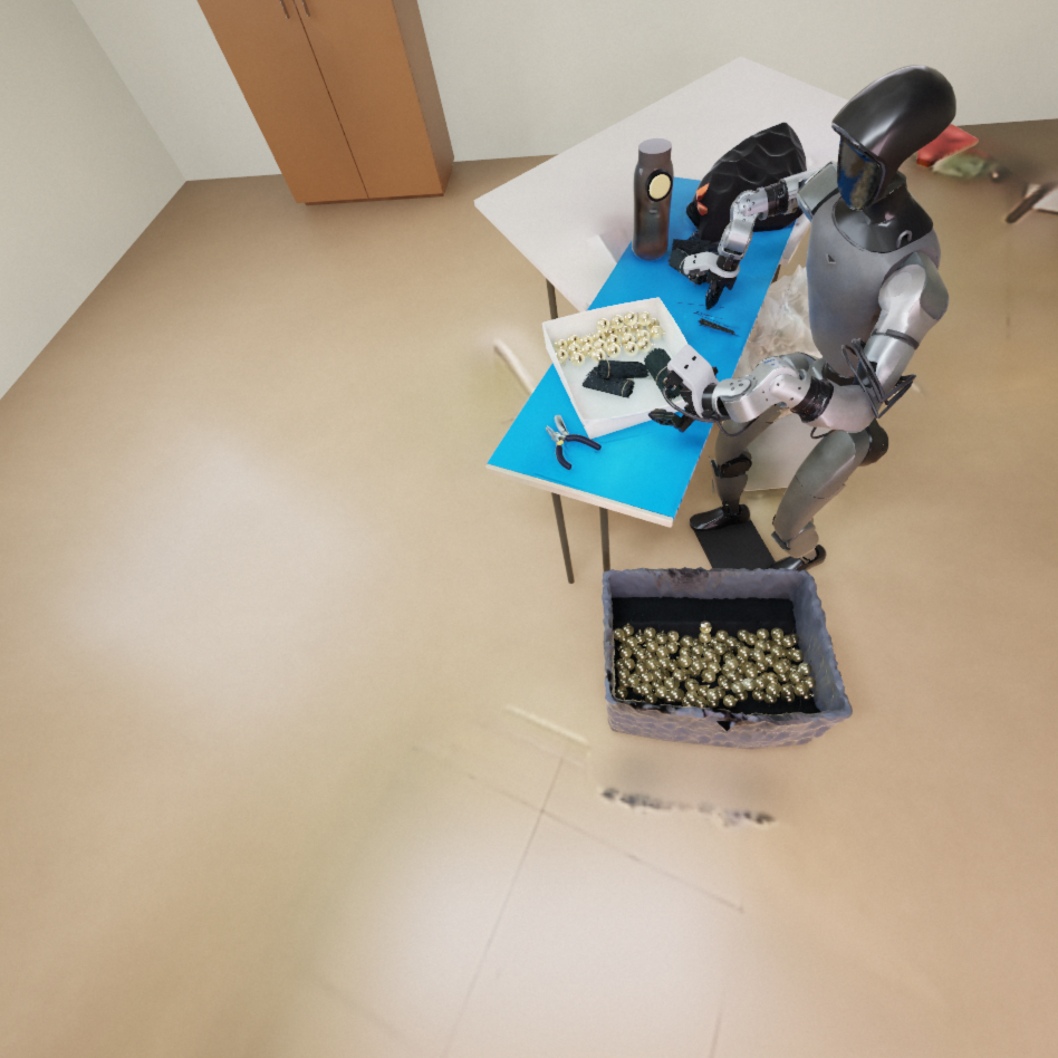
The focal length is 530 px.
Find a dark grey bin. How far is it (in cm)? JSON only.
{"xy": [673, 584], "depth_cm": 143.4}
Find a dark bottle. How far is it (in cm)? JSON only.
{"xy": [653, 169], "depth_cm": 124.1}
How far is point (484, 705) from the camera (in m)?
1.547
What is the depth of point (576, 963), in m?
1.217
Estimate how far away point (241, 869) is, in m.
1.366
